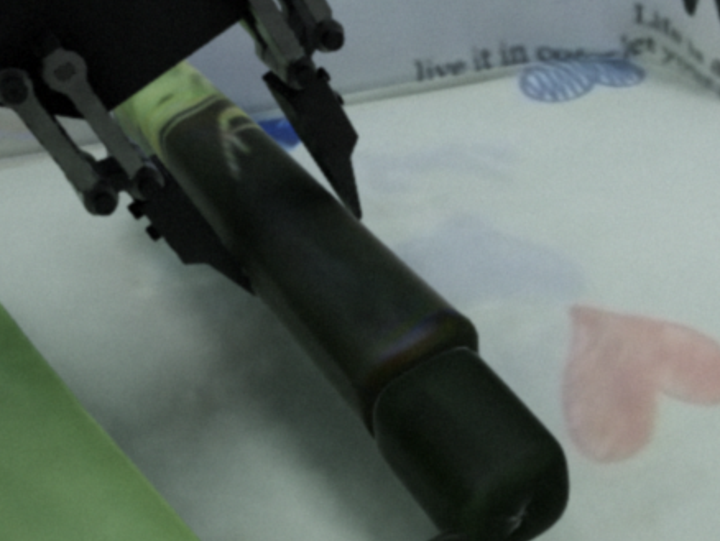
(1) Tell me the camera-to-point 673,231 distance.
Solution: 47.0 cm.
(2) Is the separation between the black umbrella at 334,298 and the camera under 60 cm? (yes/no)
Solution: Yes.
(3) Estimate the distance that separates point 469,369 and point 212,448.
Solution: 10.7 cm.
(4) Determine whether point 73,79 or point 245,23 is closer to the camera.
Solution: Point 73,79.
